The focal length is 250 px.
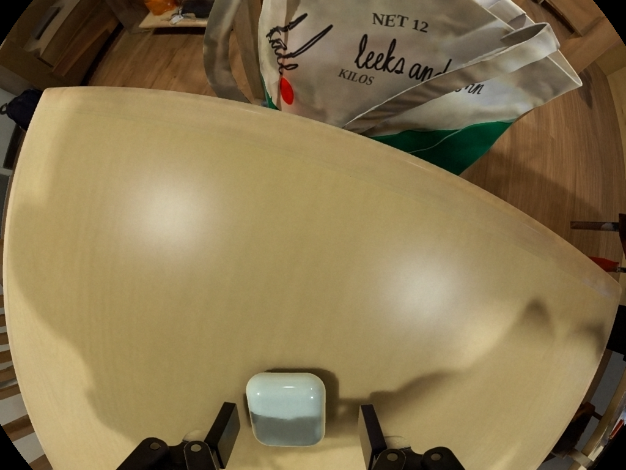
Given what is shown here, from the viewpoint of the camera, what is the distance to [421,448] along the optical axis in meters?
0.134

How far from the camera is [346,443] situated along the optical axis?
0.432ft

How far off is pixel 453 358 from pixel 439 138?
0.781 feet

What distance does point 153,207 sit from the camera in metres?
0.127

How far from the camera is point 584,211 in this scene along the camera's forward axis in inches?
37.76

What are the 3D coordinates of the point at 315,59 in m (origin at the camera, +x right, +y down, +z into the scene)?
(0.002, -0.146, 0.175)

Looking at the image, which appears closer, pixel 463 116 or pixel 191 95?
pixel 191 95

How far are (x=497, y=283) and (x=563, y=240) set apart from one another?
9.8 cm

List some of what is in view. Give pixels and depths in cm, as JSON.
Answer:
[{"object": "white rounded case", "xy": [292, 409], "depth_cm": 10.9}]

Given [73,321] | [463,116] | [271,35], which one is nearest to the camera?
[73,321]

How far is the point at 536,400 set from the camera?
0.452 feet

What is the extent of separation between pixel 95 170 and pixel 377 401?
9.63 inches

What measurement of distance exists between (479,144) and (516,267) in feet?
0.676

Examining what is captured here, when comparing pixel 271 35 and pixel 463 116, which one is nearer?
pixel 271 35

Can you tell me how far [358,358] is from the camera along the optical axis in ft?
0.431

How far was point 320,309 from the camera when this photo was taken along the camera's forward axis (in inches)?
5.15

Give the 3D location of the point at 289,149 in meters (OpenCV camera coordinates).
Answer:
(-0.013, -0.046, 0.130)

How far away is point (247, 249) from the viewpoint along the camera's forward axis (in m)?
0.129
